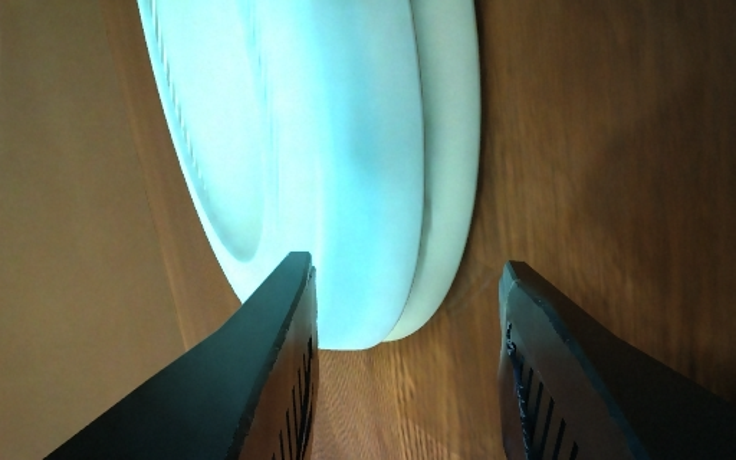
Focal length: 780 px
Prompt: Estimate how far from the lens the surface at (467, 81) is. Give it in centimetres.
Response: Approx. 14.7cm

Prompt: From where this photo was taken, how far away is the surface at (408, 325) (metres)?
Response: Approx. 0.195m

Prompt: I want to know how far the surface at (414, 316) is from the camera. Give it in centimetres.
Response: Approx. 19.0cm

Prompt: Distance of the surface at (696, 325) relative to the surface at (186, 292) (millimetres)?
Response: Approx. 417mm

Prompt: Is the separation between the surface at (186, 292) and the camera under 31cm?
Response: No

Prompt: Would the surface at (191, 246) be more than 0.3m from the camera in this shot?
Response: Yes

